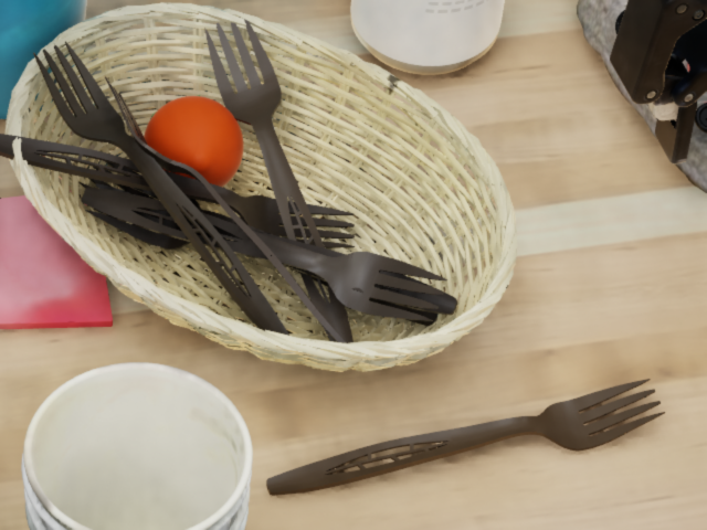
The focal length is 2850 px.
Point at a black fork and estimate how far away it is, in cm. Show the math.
Pixel: (562, 423)
Opposite edges: (282, 494), (660, 403)
Apparent size = sqrt((660 - 282)**2 + (494 - 403)**2) = 389 px
Real size ~ 16.2 cm
Distance from the camera = focal length * real size / apparent size = 2850 * 16.2 / 389 = 118.7 cm
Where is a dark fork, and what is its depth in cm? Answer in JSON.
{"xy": [104, 120], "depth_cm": 120.8}
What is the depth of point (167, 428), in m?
1.04
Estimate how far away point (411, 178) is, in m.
1.26
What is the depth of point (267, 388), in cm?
117.7
